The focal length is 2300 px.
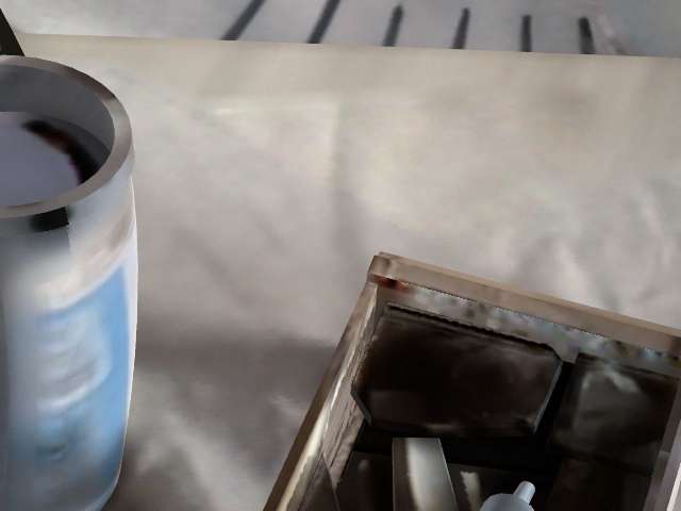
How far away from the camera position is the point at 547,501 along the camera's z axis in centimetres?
56.5

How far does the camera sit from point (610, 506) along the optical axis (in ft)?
1.854

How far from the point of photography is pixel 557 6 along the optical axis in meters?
1.283

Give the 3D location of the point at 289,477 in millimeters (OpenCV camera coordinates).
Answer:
(-12, 54, 556)

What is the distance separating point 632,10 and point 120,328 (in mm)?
769

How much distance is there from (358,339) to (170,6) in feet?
2.178

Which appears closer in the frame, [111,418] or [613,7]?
[111,418]

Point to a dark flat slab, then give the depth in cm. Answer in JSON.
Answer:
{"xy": [598, 415], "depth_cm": 58.9}

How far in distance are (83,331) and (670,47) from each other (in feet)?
2.467

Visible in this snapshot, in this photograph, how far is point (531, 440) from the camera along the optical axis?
58.8cm

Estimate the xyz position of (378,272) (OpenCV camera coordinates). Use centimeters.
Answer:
(1.0, 0.4, 61.5)

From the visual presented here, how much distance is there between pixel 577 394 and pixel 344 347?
61 mm

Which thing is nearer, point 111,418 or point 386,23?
point 111,418

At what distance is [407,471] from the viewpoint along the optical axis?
570 mm

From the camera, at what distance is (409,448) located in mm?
576

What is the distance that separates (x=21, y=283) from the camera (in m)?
0.531

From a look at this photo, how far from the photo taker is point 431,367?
0.599m
